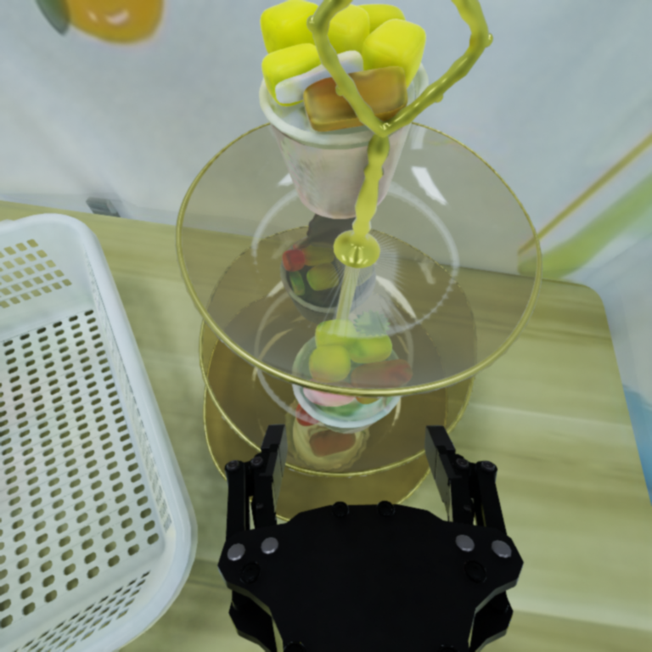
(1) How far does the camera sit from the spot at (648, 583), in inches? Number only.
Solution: 11.7
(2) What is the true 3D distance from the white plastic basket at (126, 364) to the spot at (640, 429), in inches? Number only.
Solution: 20.1
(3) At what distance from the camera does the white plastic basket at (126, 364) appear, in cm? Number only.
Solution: 25.7
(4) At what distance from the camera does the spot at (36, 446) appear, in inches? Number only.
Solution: 12.4
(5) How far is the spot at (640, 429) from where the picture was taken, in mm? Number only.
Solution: 372
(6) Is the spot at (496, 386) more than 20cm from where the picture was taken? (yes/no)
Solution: Yes.
